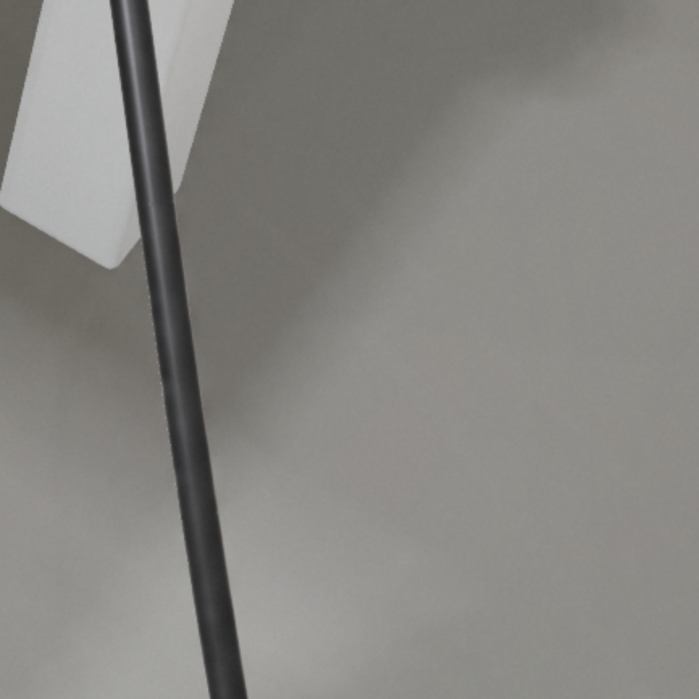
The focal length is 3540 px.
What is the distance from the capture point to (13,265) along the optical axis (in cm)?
124.7

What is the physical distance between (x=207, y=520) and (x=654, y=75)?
95.4 centimetres

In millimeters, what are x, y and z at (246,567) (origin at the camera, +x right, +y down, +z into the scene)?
(-35, 74, 1196)

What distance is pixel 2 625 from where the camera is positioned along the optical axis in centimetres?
116.3

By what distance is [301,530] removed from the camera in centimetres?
121.0

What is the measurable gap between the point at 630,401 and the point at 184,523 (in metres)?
0.851

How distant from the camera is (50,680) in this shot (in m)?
1.155

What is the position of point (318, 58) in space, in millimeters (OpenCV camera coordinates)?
(-12, -110, 1332)

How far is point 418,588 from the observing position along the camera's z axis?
3.958 feet

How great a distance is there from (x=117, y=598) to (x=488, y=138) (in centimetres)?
25.6

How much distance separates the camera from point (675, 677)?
120.8cm

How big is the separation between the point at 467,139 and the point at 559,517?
166 mm

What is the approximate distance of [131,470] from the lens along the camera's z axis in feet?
3.965

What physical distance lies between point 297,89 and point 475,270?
3.91 inches

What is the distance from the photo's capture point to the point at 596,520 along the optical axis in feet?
4.063

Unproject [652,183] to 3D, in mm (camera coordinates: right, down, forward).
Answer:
(114, -63, 1333)

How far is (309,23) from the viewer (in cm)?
134.1
